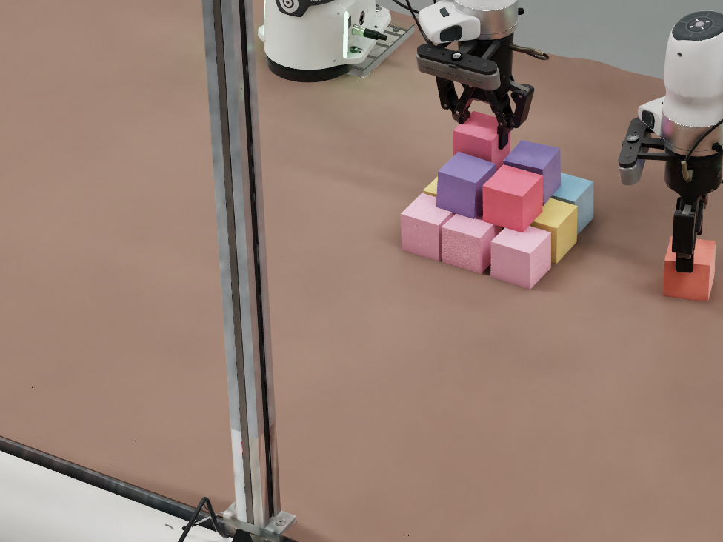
pixel 641,51 distance to camera (m)	5.64
pixel 27,76 distance to camera (m)	4.14
the red block at pixel 523,205 distance to camera (m)	3.61
the pink block at pixel 515,266 distance to camera (m)	3.62
pixel 178,105 distance to camera (m)	4.05
